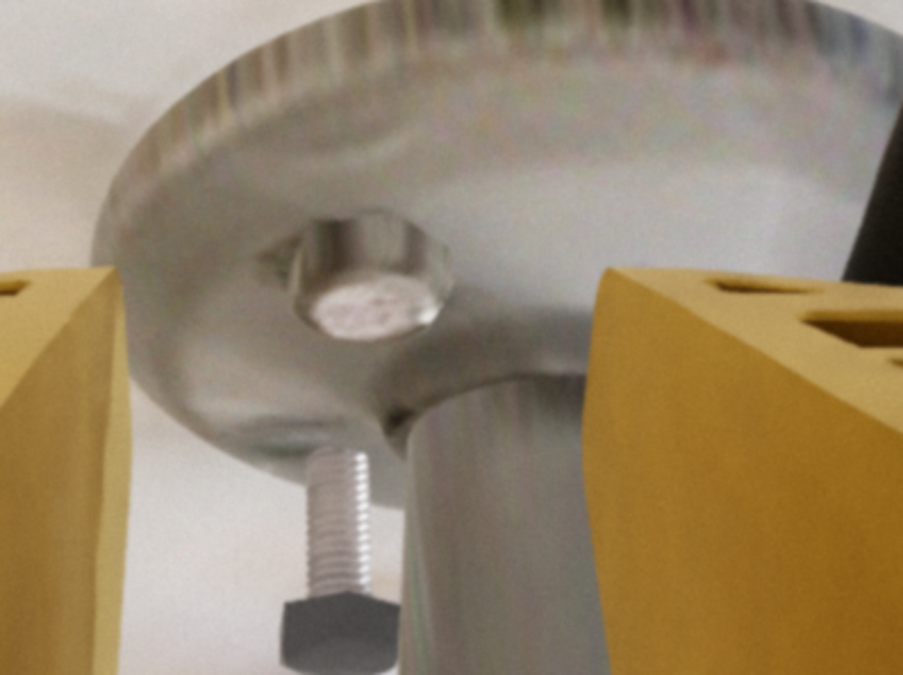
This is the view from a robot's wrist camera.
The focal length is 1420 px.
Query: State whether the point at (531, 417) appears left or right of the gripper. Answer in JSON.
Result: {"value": "right"}
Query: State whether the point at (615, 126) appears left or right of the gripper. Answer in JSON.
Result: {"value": "right"}
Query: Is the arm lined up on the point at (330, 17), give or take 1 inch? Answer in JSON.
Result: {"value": true}
